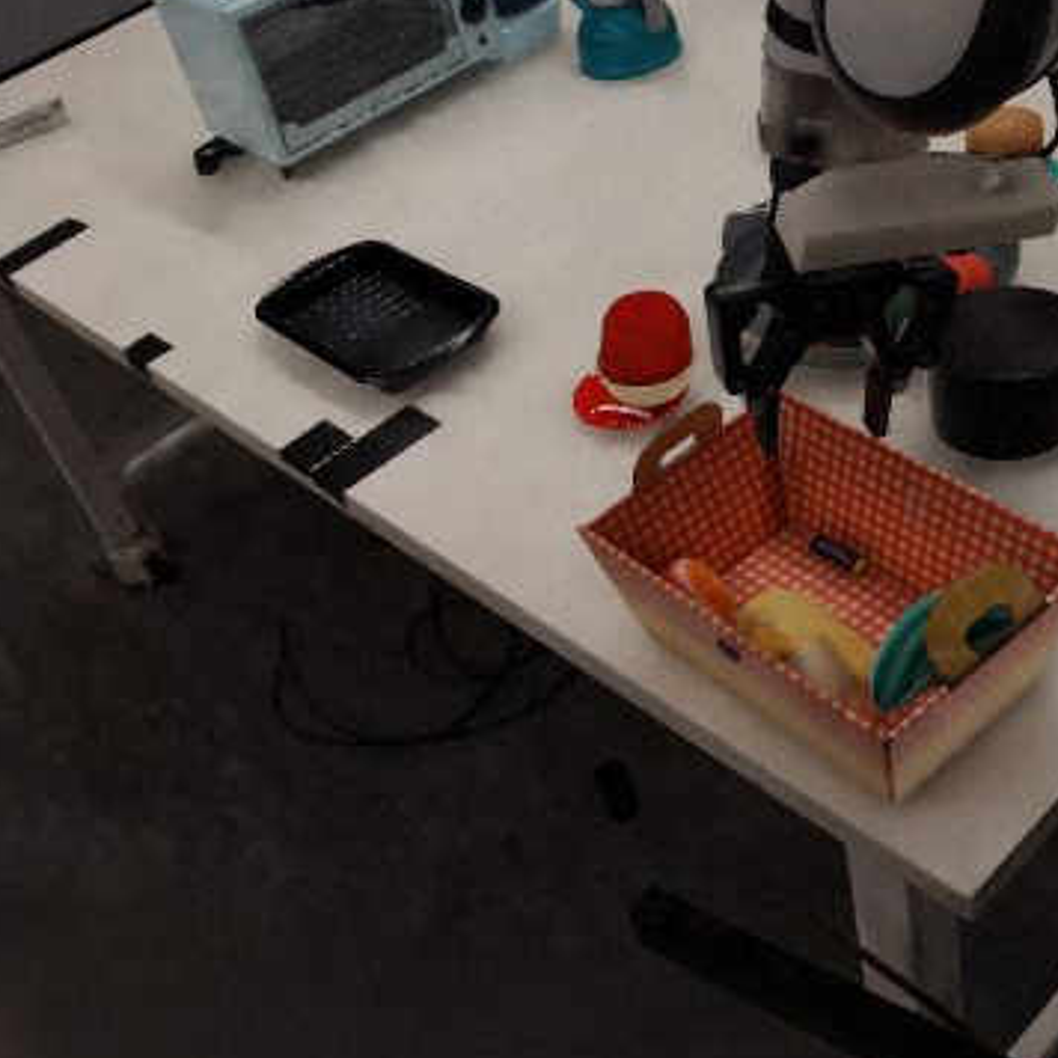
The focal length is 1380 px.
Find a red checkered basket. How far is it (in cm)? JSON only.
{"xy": [652, 527], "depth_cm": 91.1}
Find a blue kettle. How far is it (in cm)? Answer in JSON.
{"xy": [637, 37], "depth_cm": 154.3}
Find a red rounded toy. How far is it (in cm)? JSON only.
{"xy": [643, 346], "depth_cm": 106.2}
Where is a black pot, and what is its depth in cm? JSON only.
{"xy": [994, 346], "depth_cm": 103.9}
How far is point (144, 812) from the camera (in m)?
1.945
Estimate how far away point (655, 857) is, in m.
1.723
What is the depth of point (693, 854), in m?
1.715
